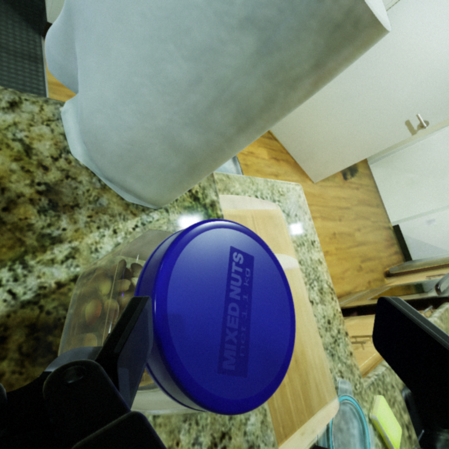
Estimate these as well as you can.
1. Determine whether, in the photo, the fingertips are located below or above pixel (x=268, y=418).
above
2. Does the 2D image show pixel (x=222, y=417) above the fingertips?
no
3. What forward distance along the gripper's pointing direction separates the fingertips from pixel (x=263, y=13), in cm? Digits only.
6.8
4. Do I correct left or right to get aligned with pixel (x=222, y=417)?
left
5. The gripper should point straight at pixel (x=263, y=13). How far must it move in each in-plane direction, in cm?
0.8 right; 14.3 up
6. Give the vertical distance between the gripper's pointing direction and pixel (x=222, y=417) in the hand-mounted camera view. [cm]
22.9 down
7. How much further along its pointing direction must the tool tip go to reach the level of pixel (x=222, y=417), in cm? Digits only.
16.3
